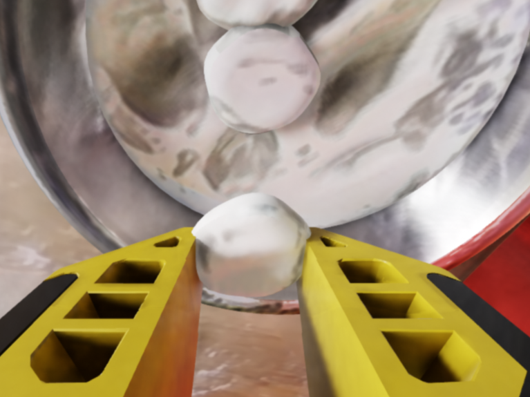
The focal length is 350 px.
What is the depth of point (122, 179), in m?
0.111
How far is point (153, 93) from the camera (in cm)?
10.0
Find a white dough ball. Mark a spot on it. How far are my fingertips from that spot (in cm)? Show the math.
Where the fingertips would meet: at (249, 242), depth ≈ 9.9 cm
White dough ball: at (271, 64), depth ≈ 8.8 cm
Ahead = object depth − fingertip depth = 8.8 − 9.9 = -1.1 cm
Right of the fingertips ≈ 0.5 cm
Down from the fingertips ≈ -4.6 cm
Straight-line distance = √(ahead² + right² + down²) = √((-1.1)² + 0.5² + (-4.6)²) = 4.8 cm
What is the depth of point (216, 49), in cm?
8.7
